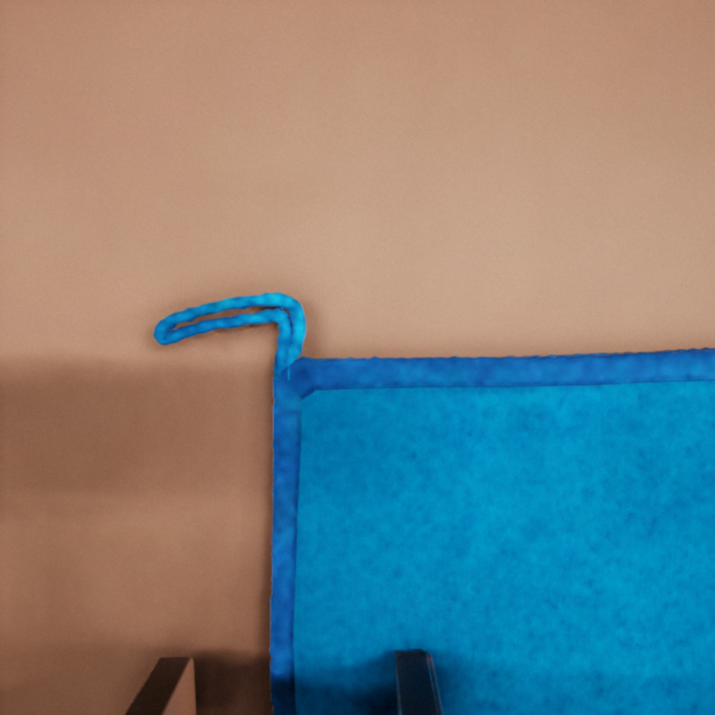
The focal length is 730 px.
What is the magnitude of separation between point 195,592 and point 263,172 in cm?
8.9

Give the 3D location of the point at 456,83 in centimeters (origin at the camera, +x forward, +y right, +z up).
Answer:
(15.1, 2.1, 5.7)

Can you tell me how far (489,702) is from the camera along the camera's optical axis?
15.1 cm

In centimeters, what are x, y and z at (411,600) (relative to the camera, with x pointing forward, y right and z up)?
(15.0, 1.1, -5.0)

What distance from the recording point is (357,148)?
151 mm

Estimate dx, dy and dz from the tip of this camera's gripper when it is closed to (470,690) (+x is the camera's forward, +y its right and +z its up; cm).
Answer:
(0.0, 3.5, 0.3)

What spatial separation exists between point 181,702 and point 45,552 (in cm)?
4.3

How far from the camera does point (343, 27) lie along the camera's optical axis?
151 millimetres

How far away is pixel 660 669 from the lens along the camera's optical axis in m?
0.15

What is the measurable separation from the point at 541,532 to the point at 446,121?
0.286ft

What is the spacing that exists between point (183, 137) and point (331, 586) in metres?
0.10

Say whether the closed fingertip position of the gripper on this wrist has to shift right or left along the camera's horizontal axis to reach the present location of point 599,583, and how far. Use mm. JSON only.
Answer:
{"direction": "right", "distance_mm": 61}

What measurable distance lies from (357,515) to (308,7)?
0.10 metres

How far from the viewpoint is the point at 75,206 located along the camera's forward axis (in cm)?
15.1

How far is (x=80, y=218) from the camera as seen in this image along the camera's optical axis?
15.1cm

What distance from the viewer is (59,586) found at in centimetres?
15.3

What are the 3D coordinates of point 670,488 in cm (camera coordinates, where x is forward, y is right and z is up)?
(15.0, 6.4, -2.7)

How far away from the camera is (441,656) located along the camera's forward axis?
149mm

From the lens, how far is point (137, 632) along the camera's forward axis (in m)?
0.15

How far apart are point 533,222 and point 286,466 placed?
7.2 centimetres

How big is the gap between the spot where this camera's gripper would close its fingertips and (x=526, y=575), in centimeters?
5.3
